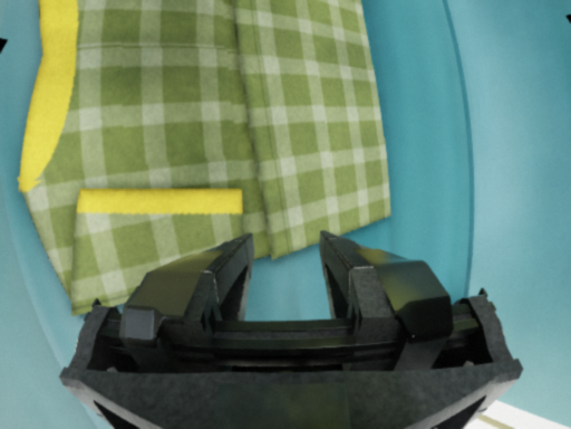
Compute the depth of the surface at x=151, y=132 in camera coordinates. Give it in millimeters.
Answer:
Approximately 169 millimeters
Compared to the surface at x=306, y=226, how much farther from the lens is the surface at x=570, y=188, in millimeters?
Answer:
Approximately 45 millimeters
distance camera the surface at x=363, y=258
Give it in millimeters.
Answer:
Approximately 102 millimeters
Tell me the distance from the camera to the surface at x=371, y=127. Give it in millimeters.
Answer:
Approximately 271 millimeters
Q: distance between the surface at x=363, y=258 and the surface at x=306, y=226, in millimeters?
Answer:
Approximately 138 millimeters
Depth of the surface at x=28, y=287 from the viewer, in millimeters?
Answer:
Approximately 135 millimeters
